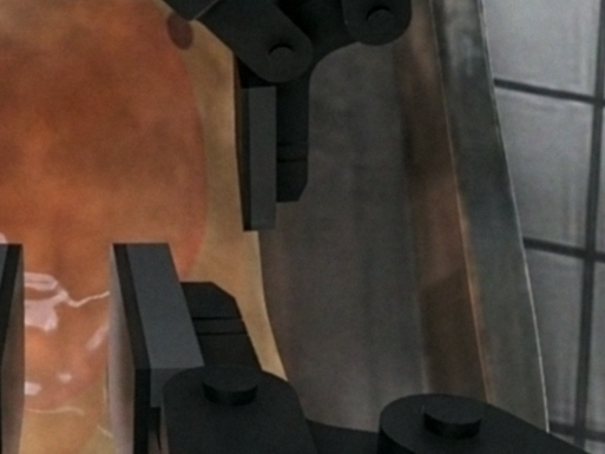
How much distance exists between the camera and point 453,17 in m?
0.35

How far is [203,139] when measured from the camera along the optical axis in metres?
0.28

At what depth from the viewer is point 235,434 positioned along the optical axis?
0.11m

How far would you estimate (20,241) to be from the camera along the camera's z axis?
256 mm

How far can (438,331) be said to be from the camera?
0.31 metres

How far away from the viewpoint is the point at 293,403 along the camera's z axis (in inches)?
4.56

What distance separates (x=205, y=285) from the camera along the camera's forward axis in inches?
6.03

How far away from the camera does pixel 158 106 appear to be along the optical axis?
0.908ft

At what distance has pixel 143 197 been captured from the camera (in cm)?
26.4
